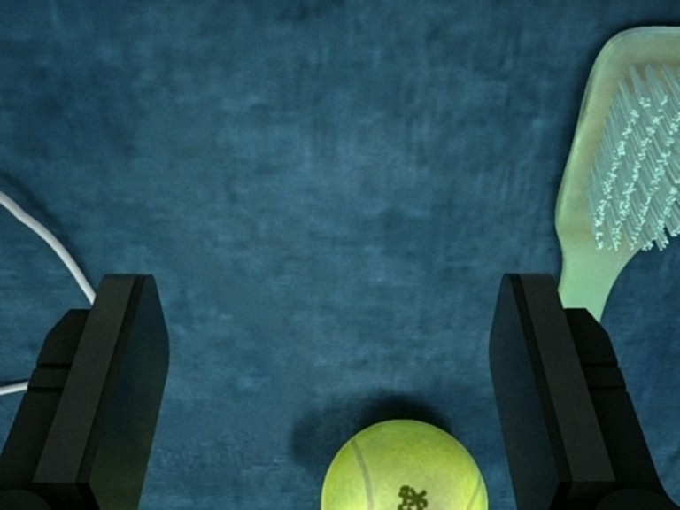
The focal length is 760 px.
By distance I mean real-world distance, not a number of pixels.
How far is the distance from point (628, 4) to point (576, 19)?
13mm

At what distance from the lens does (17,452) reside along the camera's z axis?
3.80 inches

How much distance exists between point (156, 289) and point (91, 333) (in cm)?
1.6

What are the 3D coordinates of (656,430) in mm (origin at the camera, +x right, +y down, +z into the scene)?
(134, 75, 323)

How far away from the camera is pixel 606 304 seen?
0.268 meters

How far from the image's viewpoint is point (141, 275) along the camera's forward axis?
11.4cm

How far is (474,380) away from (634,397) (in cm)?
6.7

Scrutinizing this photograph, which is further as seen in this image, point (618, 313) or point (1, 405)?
point (1, 405)

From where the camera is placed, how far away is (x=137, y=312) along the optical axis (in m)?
0.109

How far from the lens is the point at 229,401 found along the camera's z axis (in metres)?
0.309

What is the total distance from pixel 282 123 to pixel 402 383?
0.422ft

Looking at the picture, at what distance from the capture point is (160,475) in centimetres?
34.8

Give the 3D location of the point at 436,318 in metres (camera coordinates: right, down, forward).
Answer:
(0.035, 0.023, 0.273)

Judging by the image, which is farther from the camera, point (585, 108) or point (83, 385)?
point (585, 108)

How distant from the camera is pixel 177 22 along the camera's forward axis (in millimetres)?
195

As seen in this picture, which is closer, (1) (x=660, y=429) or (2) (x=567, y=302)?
(2) (x=567, y=302)

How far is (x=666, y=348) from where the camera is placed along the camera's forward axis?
0.285 metres
